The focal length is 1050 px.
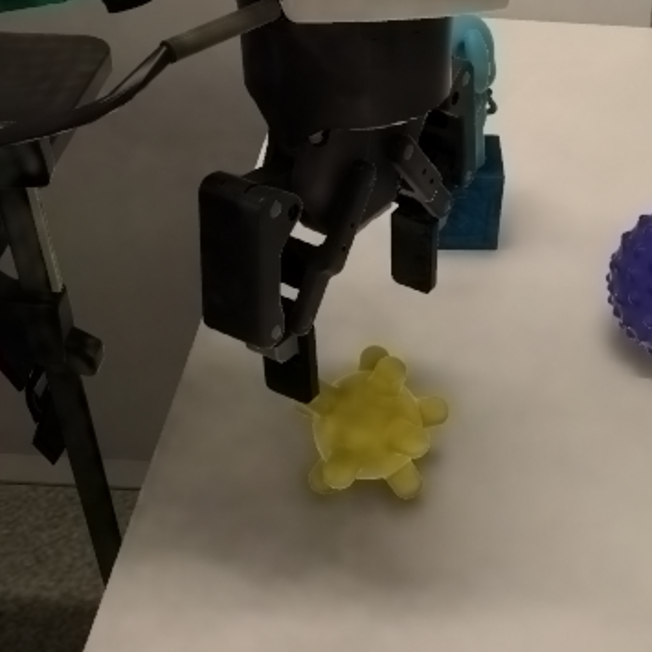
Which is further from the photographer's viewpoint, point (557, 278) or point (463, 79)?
point (557, 278)

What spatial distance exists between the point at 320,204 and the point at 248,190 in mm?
38

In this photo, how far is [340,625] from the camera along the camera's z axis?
0.434 meters

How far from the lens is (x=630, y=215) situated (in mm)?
684

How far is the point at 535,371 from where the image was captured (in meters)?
0.559

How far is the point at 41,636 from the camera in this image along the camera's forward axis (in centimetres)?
120.7

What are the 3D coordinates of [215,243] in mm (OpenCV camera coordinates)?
(-36, -28, 362)

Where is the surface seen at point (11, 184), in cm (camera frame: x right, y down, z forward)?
(-12.9, -5.8, 46.3)

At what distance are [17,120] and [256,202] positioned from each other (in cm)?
26.7

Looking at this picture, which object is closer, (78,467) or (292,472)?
(292,472)

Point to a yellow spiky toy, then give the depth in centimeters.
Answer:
(357, 412), 46.1 centimeters

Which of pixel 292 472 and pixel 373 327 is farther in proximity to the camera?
pixel 373 327

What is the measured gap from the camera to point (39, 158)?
1.493ft

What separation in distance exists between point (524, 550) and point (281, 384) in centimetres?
13.6

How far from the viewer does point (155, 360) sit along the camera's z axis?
4.169 feet

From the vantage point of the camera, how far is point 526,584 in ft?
1.460

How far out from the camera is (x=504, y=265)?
2.103ft

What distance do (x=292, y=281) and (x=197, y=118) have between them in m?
0.703
